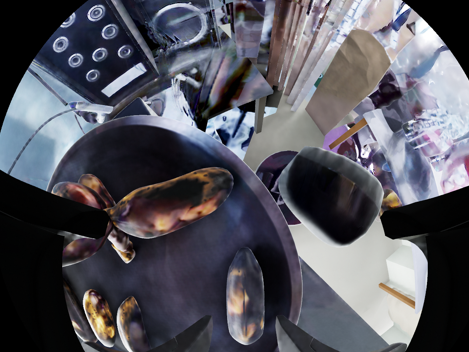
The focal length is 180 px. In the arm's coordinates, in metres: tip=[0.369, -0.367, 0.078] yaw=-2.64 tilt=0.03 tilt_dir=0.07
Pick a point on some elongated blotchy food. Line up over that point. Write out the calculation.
Elongated blotchy food: pixel (249, 292)
Spot straight below the gripper: (244, 317)
Gap right in the picture: about 0.003 m
Gap up in the picture: about 0.019 m
Picture right, in the arm's axes = (cos(yaw), sin(yaw)) = (cos(-2.64), sin(-2.64)) = (-0.877, -0.481)
Picture up, in the arm's axes = (-sin(yaw), cos(yaw)) = (0.481, -0.877)
Move = gap right * picture right + gap up * picture up = 0.003 * (-0.877, -0.481) + 0.019 * (0.481, -0.877) = (0.007, -0.018) m
Target = tip + move = (0.369, -0.367) + (0.007, -0.018) = (0.376, -0.385) m
Distance to move = sqrt(0.007^2 + (-0.018)^2) = 0.019 m
Lined up already (within 0.02 m)? 0.019 < 0.02, so yes
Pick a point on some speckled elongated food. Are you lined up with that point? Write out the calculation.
Speckled elongated food: pixel (103, 313)
Spot straight below the gripper: (244, 317)
Gap right in the picture: about -0.137 m
Gap up in the picture: about -0.031 m (measured parallel to the ground, though from here the point appears above the landing spot)
Picture right, in the arm's axes = (cos(yaw), sin(yaw)) = (cos(-2.64), sin(-2.64)) = (-0.877, -0.481)
Picture up, in the arm's axes = (-sin(yaw), cos(yaw)) = (0.481, -0.877)
Move = gap right * picture right + gap up * picture up = -0.137 * (-0.877, -0.481) + (-0.031) * (0.481, -0.877) = (0.105, 0.093) m
Target = tip + move = (0.369, -0.367) + (0.105, 0.093) = (0.474, -0.274) m
Distance to move = sqrt(0.105^2 + 0.093^2) = 0.140 m
Lined up (within 0.02 m)? 0.140 >= 0.02, so no
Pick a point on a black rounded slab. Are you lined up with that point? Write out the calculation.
Black rounded slab: pixel (343, 188)
Spot straight below the gripper: (244, 317)
Gap right in the picture: about 0.177 m
Gap up in the picture: about 0.108 m
Picture right, in the arm's axes = (cos(yaw), sin(yaw)) = (cos(-2.64), sin(-2.64)) = (-0.877, -0.481)
Picture up, in the arm's axes = (-sin(yaw), cos(yaw)) = (0.481, -0.877)
Move = gap right * picture right + gap up * picture up = 0.177 * (-0.877, -0.481) + 0.108 * (0.481, -0.877) = (-0.103, -0.180) m
Target = tip + move = (0.369, -0.367) + (-0.103, -0.180) = (0.266, -0.547) m
Distance to move = sqrt((-0.103)^2 + (-0.180)^2) = 0.207 m
Lined up (within 0.02 m)? 0.207 >= 0.02, so no
